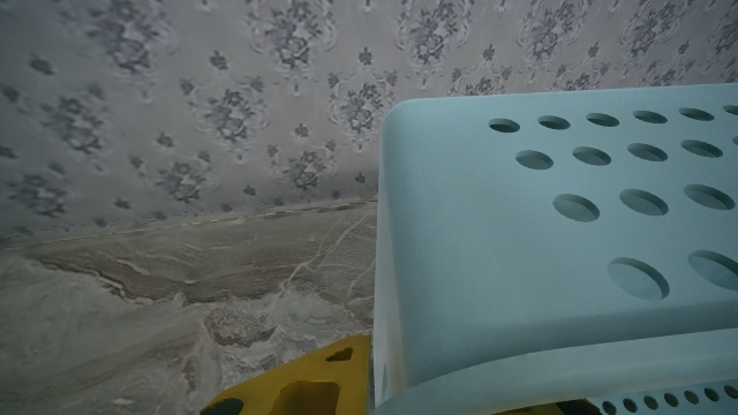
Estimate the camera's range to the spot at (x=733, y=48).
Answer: roughly 38.0 cm
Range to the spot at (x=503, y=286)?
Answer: roughly 5.1 cm
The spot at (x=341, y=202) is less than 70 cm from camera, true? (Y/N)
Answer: Y
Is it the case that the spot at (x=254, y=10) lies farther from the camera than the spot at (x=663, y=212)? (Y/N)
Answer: Y
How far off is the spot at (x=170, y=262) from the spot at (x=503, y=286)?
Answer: roughly 31.4 cm
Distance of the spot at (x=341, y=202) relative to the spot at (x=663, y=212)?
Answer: roughly 32.1 cm
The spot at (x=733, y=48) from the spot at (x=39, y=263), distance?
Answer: roughly 72.9 cm
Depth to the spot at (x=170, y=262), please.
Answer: roughly 29.6 cm
